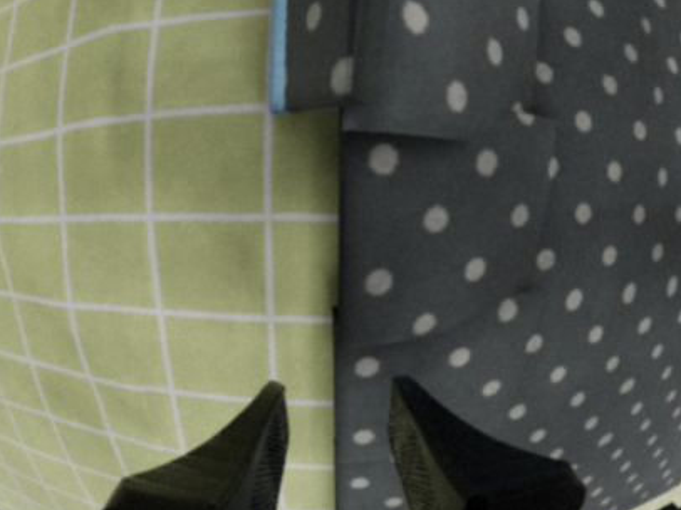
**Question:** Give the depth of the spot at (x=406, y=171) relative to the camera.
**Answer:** 3.8 inches.

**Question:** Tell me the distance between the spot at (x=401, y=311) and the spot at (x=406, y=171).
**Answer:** 1.7 inches.

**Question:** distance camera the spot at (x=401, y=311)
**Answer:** 4.4 inches.

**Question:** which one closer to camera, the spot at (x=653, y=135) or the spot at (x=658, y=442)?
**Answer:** The spot at (x=653, y=135).

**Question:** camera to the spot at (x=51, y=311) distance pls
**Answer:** 5.1 inches.

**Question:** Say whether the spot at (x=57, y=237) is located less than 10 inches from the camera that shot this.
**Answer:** Yes.

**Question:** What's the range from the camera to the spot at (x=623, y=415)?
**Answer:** 5.7 inches.

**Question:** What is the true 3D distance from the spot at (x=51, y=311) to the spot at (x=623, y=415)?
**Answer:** 11.9 inches.

